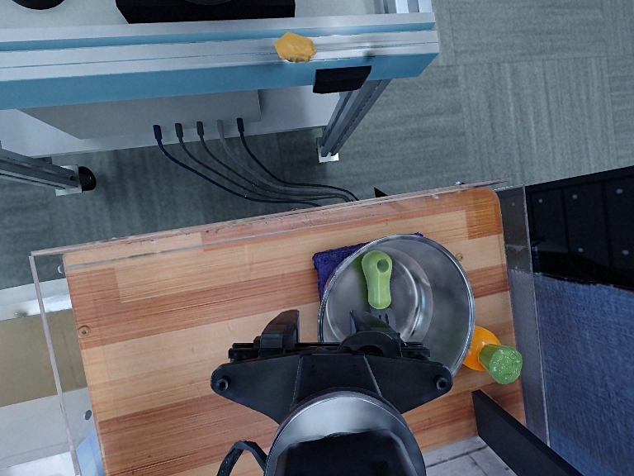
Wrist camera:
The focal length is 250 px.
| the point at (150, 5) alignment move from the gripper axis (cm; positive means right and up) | (-14, +24) |
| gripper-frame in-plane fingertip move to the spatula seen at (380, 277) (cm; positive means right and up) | (+4, +3) |
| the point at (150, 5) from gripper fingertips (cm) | 28 |
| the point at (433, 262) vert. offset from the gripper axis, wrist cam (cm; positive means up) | +4 |
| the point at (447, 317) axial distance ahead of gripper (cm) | 3 |
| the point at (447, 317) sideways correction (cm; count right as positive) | +10 |
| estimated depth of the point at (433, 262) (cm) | 20 |
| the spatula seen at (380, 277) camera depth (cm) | 20 |
